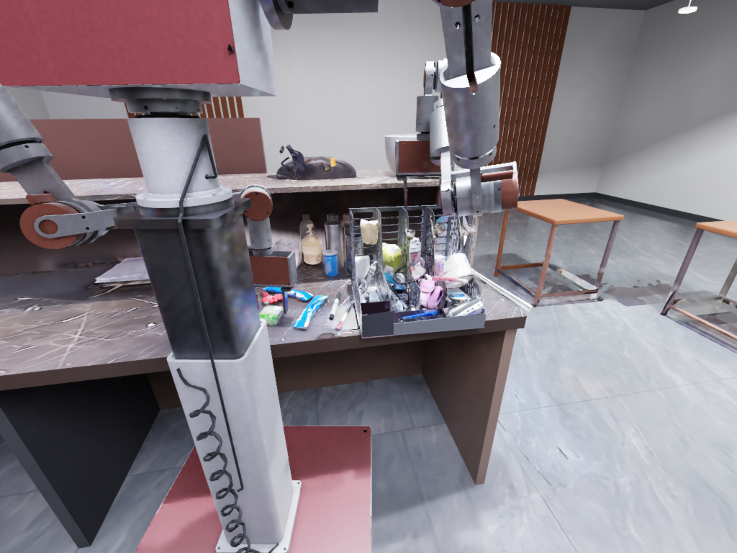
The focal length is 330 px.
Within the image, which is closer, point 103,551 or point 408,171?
point 408,171

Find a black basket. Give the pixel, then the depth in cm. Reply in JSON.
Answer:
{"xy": [377, 294], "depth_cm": 102.6}

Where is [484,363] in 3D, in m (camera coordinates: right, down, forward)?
(0.388, 0.294, 1.092)

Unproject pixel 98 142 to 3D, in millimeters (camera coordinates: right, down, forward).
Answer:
(-936, -465, 1125)

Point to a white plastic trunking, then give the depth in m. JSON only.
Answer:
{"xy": [518, 302], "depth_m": 0.956}

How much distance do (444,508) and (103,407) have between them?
4.237 ft

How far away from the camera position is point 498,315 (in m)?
0.910

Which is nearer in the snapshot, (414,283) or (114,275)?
(414,283)

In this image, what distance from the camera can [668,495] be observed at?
1201 mm

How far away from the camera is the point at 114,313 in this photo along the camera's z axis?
0.945 m

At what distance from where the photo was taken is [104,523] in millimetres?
1136

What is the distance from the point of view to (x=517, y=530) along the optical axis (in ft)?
3.615

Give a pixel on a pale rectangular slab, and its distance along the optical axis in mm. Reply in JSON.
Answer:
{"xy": [136, 270], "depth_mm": 1130}

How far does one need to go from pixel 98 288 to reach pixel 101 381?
361mm

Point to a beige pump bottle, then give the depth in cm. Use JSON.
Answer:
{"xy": [310, 246], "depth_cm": 120.6}

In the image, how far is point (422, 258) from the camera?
3.531 feet

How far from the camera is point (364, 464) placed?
0.997m

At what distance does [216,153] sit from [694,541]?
2109mm

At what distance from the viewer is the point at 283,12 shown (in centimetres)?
42.1

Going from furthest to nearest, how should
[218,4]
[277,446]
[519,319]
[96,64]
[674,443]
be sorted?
[674,443] > [519,319] > [277,446] > [96,64] > [218,4]

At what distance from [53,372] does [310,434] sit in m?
0.704
